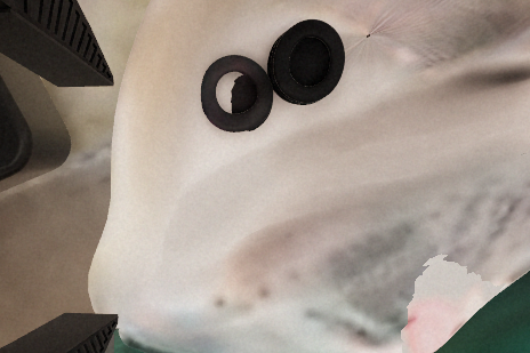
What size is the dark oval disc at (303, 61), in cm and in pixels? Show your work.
Physical size ~ 9.3 cm
Edges: (270, 61), (344, 61)
Size in the image = 344 - 270 = 74 px
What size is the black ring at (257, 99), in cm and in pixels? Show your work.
Physical size ~ 9.4 cm
Edges: (237, 54), (237, 132)
Size in the image = 132 - 54 = 78 px
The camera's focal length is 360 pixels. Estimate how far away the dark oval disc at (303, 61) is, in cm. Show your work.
Distance = focal length * physical size / size in the image = 360 * 9.3 / 74 = 45.2 cm
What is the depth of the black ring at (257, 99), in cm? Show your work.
Distance = focal length * physical size / size in the image = 360 * 9.4 / 78 = 43.4 cm
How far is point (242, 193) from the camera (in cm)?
48.6
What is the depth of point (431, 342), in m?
0.286
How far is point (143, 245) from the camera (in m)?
0.316
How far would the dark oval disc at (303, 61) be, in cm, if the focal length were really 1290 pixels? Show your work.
Distance = focal length * physical size / size in the image = 1290 * 9.3 / 74 = 162.1 cm
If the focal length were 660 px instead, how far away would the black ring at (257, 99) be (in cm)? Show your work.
Distance = focal length * physical size / size in the image = 660 * 9.4 / 78 = 79.5 cm
